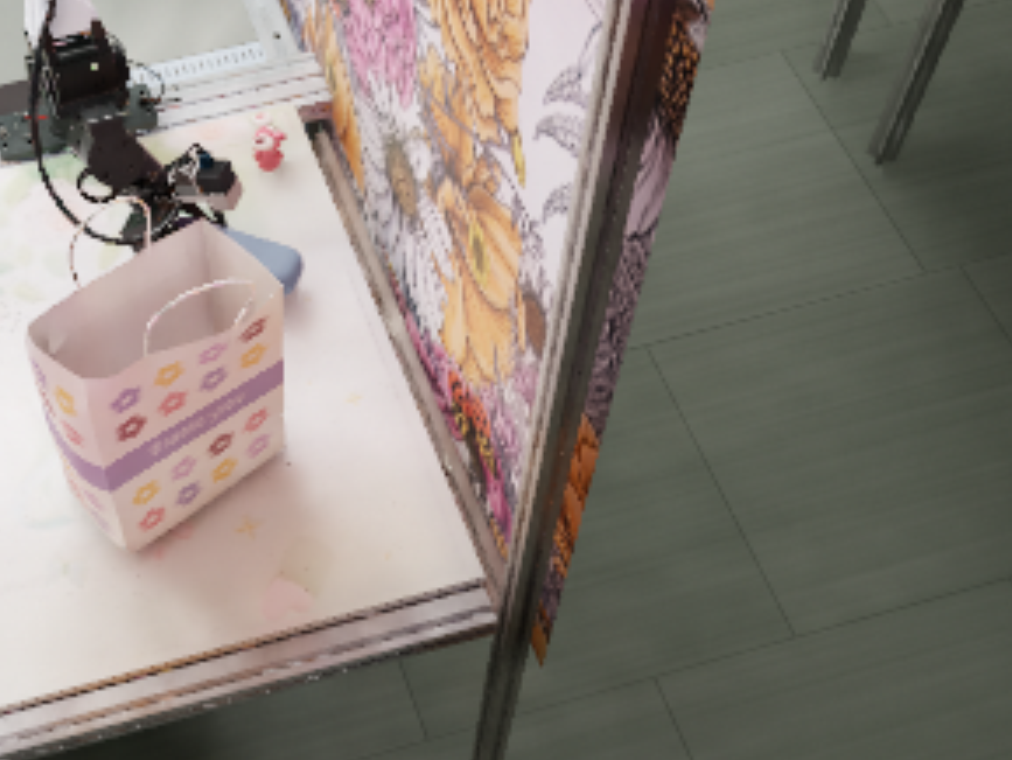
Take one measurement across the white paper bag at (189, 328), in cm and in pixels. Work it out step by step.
Real span ≈ 25.3 cm
Edge pixels: (49, 429), (269, 272)
Apparent span = sqrt((269 - 49)^2 + (429 - 272)^2) = 270 px
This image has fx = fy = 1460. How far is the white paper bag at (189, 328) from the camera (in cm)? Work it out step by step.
Distance from the camera = focal length * real span / apparent span = 1460 * 25.3 / 270 = 136.8 cm
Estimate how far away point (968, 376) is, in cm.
250.3
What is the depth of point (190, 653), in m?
1.448
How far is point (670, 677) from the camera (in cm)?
225.1
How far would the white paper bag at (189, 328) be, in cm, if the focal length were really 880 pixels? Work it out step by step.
Distance from the camera = focal length * real span / apparent span = 880 * 25.3 / 270 = 82.5 cm
